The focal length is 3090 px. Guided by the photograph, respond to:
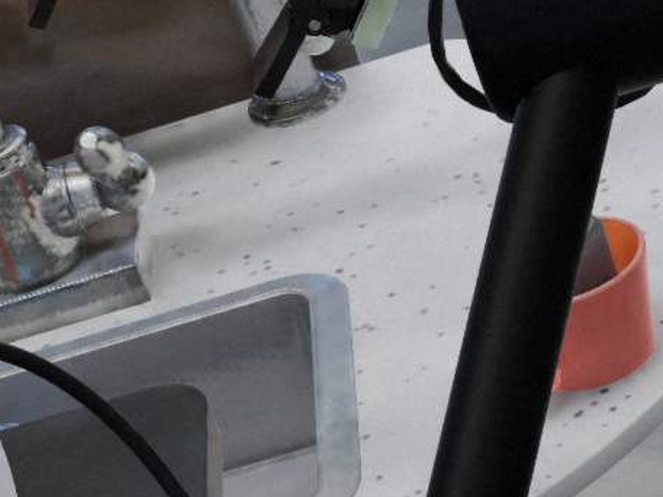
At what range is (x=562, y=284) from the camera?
0.503 m

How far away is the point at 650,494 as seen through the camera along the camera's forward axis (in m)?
2.025

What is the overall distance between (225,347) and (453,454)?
72.8cm

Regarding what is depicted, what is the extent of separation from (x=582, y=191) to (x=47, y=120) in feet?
2.927

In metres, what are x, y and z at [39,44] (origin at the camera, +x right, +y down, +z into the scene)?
(-0.129, -0.090, 1.364)

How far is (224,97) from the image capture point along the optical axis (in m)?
1.379

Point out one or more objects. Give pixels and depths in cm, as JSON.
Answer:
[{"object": "tap lever", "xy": [109, 174], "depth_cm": 120.1}]

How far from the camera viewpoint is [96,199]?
123.7 cm

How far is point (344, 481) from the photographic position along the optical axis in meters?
1.078

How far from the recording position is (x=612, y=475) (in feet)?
6.750

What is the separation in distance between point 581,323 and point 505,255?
0.561m

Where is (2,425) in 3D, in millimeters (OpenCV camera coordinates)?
(-127, 69, 1194)

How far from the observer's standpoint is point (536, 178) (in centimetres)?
50.6

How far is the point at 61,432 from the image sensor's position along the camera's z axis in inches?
34.33
